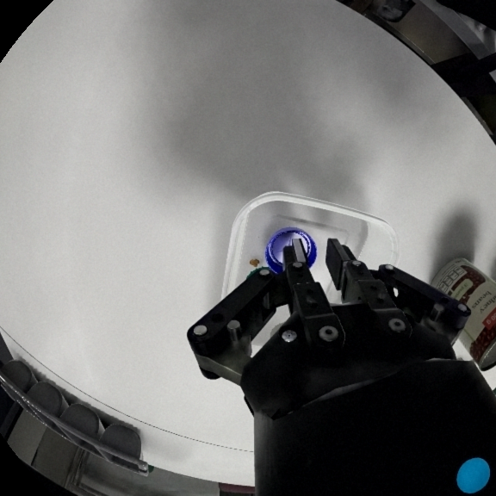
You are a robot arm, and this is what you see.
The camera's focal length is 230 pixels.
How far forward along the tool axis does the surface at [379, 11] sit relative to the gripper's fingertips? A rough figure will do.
12 centimetres

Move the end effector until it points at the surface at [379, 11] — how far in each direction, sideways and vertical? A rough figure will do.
Right by 11 centimetres, then up by 28 centimetres

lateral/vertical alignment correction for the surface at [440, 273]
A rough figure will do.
Right by 15 centimetres, then down by 4 centimetres

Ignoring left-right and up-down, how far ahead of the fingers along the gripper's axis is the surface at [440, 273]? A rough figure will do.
2 centimetres

